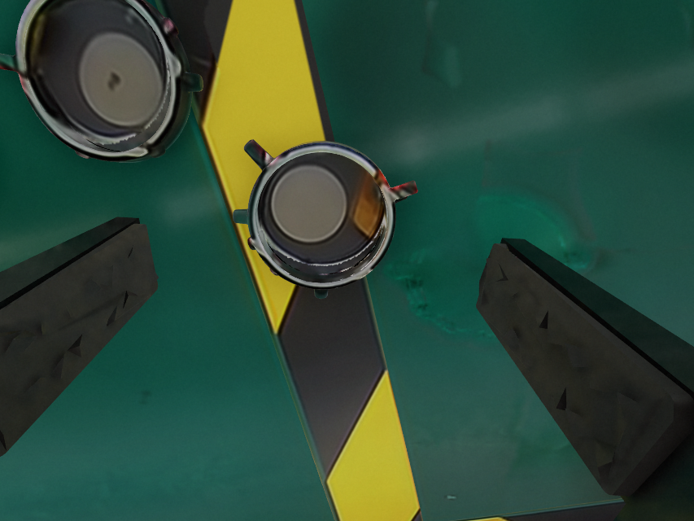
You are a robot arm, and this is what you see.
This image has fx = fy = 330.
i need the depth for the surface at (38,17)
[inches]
3.4 in
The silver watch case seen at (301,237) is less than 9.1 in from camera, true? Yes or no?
Yes
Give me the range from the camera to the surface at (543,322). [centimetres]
5.1 cm
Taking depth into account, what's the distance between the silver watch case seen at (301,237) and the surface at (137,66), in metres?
0.071 m
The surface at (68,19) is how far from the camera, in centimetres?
9.0 cm
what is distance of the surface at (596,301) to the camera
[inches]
1.9 in
